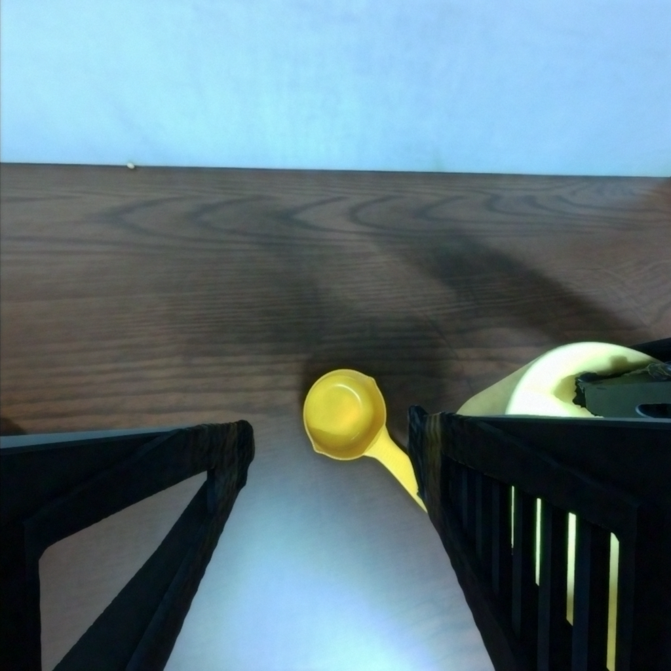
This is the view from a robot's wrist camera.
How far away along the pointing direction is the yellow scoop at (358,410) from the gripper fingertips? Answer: 11.5 centimetres
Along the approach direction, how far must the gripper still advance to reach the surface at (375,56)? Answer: 18.0 centimetres
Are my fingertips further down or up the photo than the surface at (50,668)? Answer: Up
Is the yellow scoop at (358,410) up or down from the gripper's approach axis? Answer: Down
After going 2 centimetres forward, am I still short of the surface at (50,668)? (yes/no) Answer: Yes
